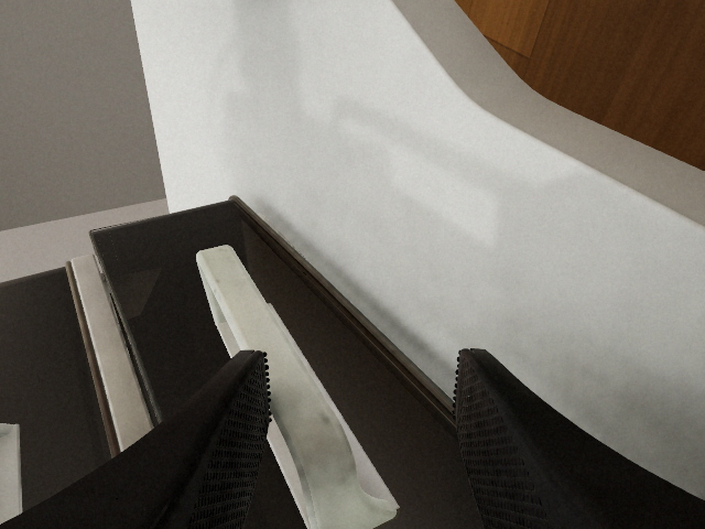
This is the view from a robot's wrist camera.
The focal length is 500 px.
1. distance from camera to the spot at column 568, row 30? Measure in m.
0.883
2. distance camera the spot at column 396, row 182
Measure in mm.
167
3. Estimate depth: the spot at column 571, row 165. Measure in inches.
4.3
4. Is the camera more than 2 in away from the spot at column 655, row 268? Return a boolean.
true
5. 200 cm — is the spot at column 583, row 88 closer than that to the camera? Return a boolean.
true
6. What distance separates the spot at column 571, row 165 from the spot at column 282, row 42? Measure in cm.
14.9
